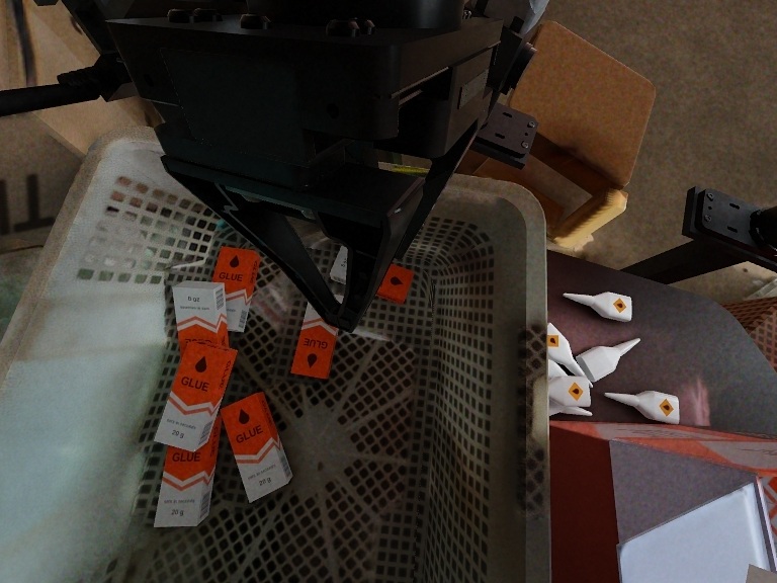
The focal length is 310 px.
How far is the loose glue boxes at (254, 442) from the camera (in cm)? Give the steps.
True span ≈ 9.3 cm
Edges: (239, 399), (272, 491)
Span in the image = √((272 - 239)² + (491 - 399)²) = 98 px
Distance = focal length × true span / span in the image = 310 × 9.3 / 98 = 29.4 cm
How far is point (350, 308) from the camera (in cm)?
12.3
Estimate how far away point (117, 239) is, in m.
0.25
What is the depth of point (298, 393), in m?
0.34
